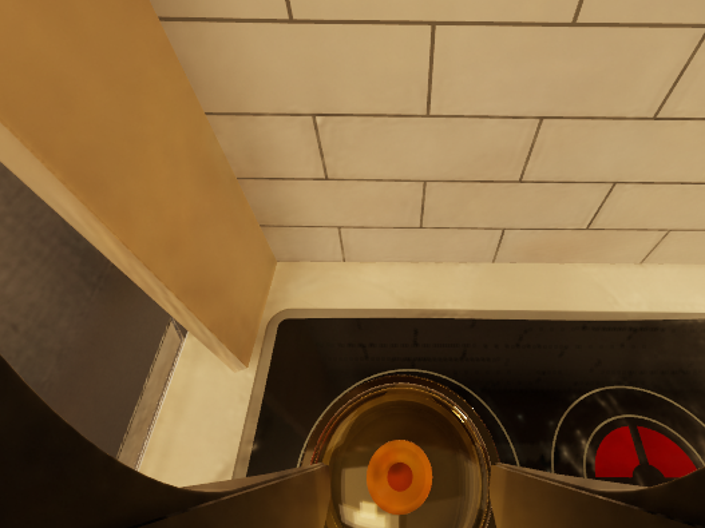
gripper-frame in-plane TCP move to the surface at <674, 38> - 10 cm to the right / 13 cm up.
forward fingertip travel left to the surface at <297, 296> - 14 cm.
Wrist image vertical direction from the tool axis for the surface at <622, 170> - Up.
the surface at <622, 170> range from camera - 19 cm.
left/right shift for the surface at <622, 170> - 11 cm to the right.
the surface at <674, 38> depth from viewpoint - 14 cm.
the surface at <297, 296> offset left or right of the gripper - 7 cm to the left.
